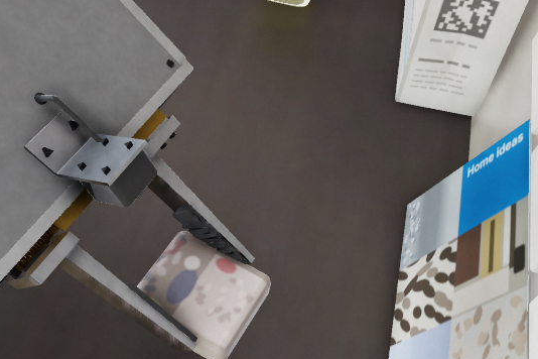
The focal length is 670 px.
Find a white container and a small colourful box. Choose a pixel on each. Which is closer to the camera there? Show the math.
White container: at (455, 22), depth ≈ 52.1 cm
Small colourful box: at (225, 287), depth ≈ 36.8 cm
Compare the depths: 36.8 < 52.1
Closer: small colourful box
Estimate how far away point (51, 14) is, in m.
0.312
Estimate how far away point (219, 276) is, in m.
0.371
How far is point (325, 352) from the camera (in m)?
0.474
